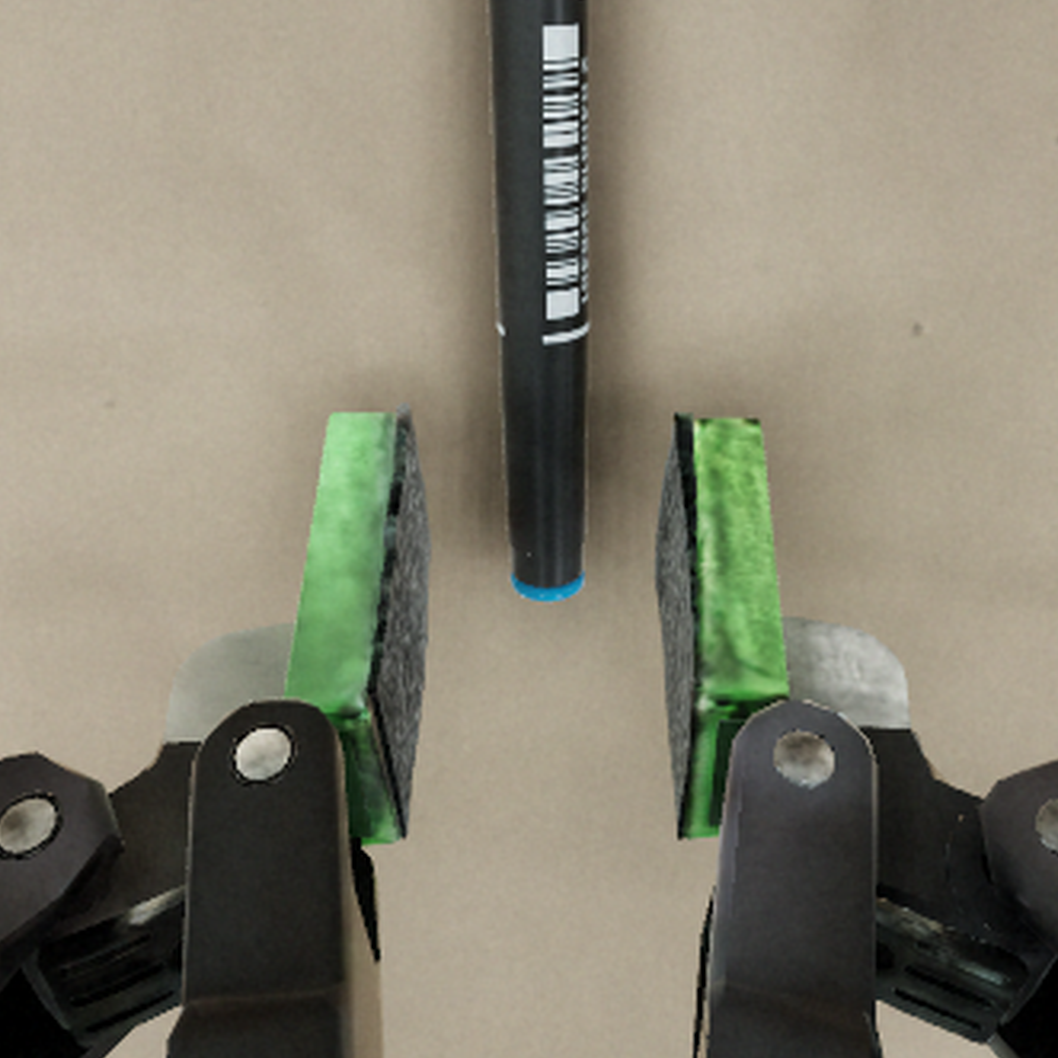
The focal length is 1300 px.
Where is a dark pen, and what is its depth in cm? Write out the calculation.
Pixel: (541, 46)
Opposite edges: (492, 167), (587, 167)
Apparent size = 587 - 492 = 95 px
Actual size: about 1.0 cm
Depth = focal length * actual size / apparent size = 1300 * 1.0 / 95 = 13.7 cm
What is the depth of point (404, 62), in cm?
14.3
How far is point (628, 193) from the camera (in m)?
0.149
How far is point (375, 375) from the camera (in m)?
0.158
